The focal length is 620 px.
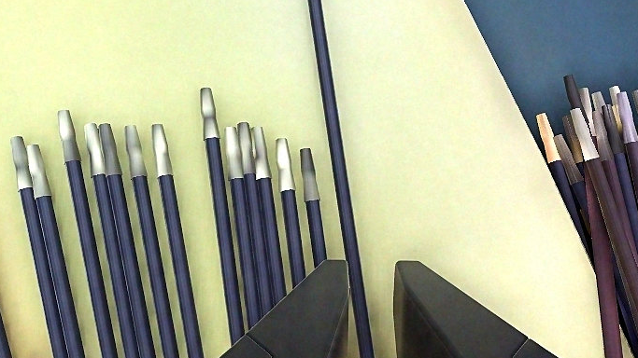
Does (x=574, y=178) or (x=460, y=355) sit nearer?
(x=460, y=355)

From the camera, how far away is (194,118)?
0.407 feet

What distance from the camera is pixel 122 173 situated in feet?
0.397

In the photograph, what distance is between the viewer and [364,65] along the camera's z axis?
12.8 cm

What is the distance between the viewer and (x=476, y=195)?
123 millimetres

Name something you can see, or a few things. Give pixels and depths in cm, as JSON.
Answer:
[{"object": "thin dark stick", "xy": [331, 122], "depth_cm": 12.2}, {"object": "pale-tipped navy rod", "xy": [209, 117], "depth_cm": 12.2}]

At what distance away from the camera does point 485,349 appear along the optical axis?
0.071 m

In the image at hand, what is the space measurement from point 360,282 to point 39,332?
59 millimetres

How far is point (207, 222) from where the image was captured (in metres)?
0.120

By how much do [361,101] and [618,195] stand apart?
5.4 centimetres

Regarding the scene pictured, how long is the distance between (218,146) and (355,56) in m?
0.034

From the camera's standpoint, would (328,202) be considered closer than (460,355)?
No

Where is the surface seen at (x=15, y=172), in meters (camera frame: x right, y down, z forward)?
(-0.058, -0.001, 0.120)

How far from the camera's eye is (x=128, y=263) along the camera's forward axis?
11.5 centimetres

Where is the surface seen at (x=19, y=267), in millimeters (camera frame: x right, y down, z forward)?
(-56, 16, 117)

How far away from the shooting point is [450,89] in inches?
5.03

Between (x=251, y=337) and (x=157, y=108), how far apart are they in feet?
0.210
